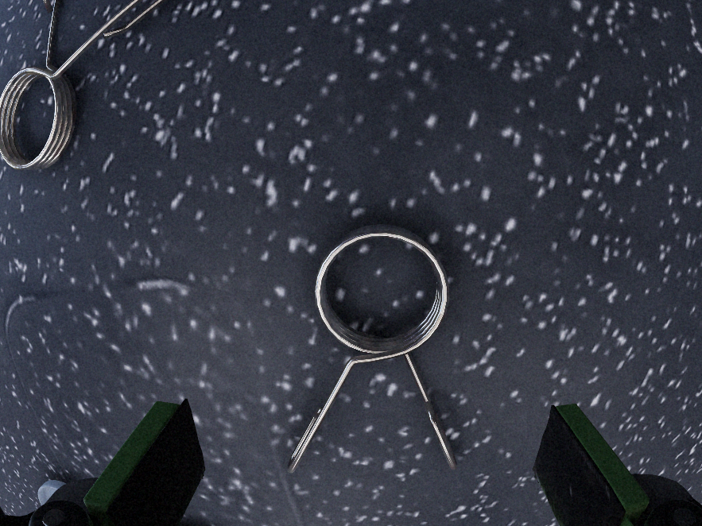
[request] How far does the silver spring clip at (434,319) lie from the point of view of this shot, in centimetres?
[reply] 16.8 cm
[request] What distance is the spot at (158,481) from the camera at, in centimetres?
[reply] 6.6 cm
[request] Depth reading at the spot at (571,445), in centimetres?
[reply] 6.7 cm
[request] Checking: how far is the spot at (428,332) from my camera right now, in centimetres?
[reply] 16.8 cm
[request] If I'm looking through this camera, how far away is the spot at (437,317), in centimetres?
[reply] 16.6 cm
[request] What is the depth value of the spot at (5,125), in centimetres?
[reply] 16.0 cm
